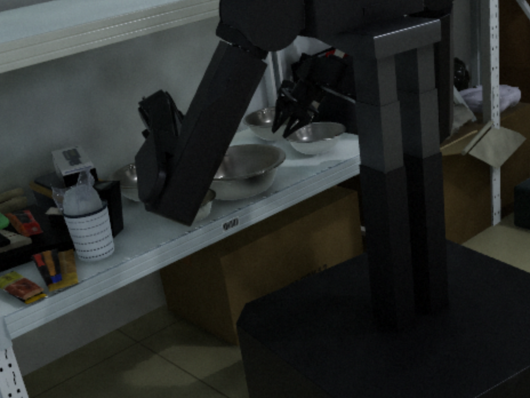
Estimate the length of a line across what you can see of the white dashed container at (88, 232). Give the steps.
Real size ≈ 8.4 cm
Edges: (72, 238), (110, 225)
Size in the image = √((110 − 72)² + (238 − 225)²) = 40 px
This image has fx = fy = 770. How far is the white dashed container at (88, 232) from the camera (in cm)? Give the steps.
Depth = focal length × real size ÷ size in the image = 770 × 8.4 ÷ 40 = 161.7 cm
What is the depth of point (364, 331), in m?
1.610
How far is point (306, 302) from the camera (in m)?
1.751
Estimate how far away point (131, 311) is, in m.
2.271
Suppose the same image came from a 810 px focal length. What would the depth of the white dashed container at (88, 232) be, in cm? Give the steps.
Depth = focal length × real size ÷ size in the image = 810 × 8.4 ÷ 40 = 170.1 cm
